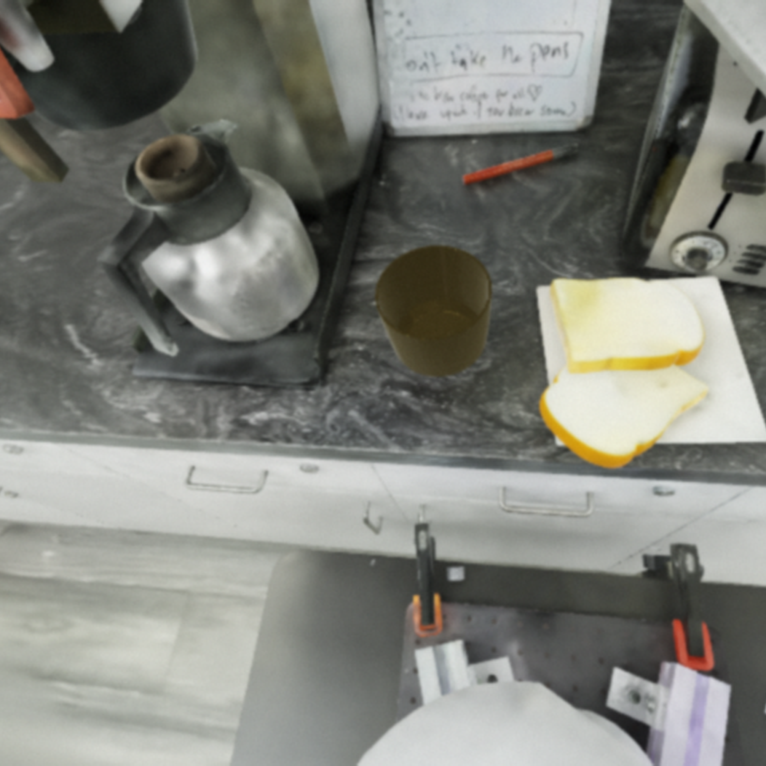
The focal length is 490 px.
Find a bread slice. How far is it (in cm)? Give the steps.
Location: (619, 305)
Opposite edges: (557, 326), (701, 322)
Apparent size = sqrt((701 - 557)**2 + (326 - 322)**2) = 144 px
True size ~ 13.5 cm
Distance = focal length * true size / apparent size = 490 * 13.5 / 144 = 45.9 cm
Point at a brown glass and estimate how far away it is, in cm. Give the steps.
Location: (446, 289)
Opposite edges: (433, 245), (433, 376)
Apparent size = 376 - 245 = 131 px
True size ~ 12.7 cm
Distance = focal length * true size / apparent size = 490 * 12.7 / 131 = 47.5 cm
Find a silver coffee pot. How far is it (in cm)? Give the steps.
Location: (222, 241)
Opposite edges: (123, 299), (284, 191)
Apparent size = sqrt((284 - 123)**2 + (299 - 191)**2) = 194 px
True size ~ 18.2 cm
Distance = focal length * true size / apparent size = 490 * 18.2 / 194 = 46.0 cm
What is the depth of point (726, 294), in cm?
52.2
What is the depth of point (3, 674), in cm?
123.5
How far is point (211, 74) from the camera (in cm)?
46.9
